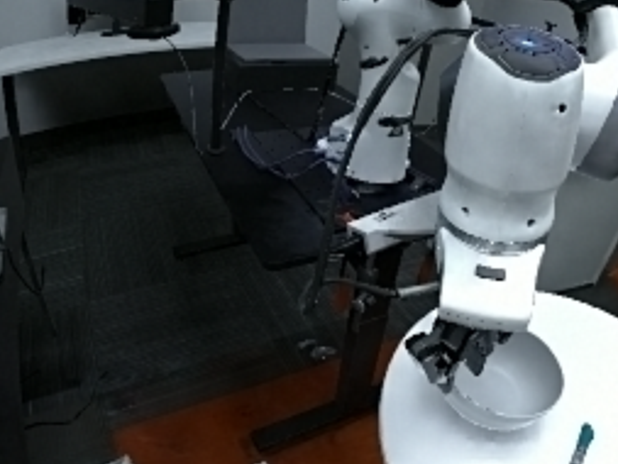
Prompt: What is the distance between the camera and the spot at (x=177, y=233)?
Response: 208 cm.

Prompt: Which is the far one, the spot at (x=326, y=423) or the spot at (x=511, y=426)?
Response: The spot at (x=326, y=423) is the farther one.

Prompt: Quick one: depth of the spot at (x=194, y=338)?
Response: The camera is 156 cm from the spot at (x=194, y=338).

Prompt: Please compare the spot at (x=580, y=272) and the spot at (x=211, y=431) and say which is nearer to the camera.
Response: That's the spot at (x=211, y=431).

Prompt: Estimate the distance from the camera to the spot at (x=291, y=421).
Response: About 126 cm.

